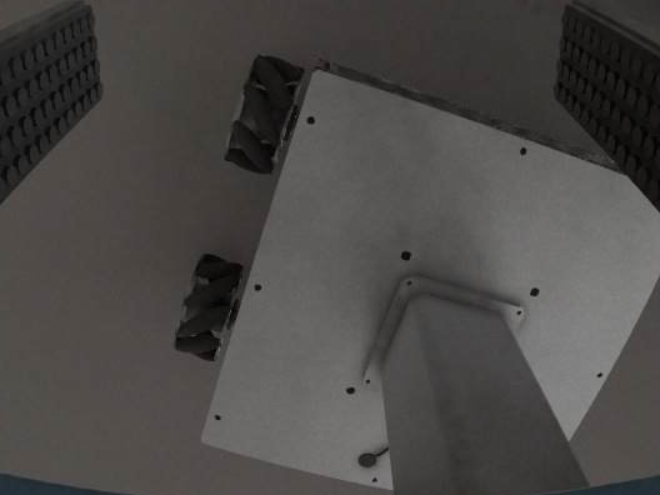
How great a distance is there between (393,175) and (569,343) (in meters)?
0.36

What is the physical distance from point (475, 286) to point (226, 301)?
43.6 centimetres

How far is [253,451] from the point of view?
894mm

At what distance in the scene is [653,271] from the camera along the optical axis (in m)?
0.78

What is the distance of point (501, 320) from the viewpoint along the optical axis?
76.9cm

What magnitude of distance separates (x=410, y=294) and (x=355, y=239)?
0.10 metres

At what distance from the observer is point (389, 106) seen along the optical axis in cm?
69.6

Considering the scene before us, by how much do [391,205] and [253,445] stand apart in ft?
1.41

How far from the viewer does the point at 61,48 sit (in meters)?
0.10

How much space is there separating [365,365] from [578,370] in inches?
12.45

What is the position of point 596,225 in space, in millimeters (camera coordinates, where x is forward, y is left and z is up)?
(752, -354, 21)

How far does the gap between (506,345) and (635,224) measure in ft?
0.83

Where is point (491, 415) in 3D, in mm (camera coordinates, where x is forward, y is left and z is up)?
(552, -152, -164)

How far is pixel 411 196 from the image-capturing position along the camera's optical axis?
2.420 ft

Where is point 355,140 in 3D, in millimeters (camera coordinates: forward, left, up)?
(712, -31, 127)

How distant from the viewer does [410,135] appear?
2.326 ft

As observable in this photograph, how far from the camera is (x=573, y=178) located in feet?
2.39

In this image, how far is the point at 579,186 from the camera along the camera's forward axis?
0.73m
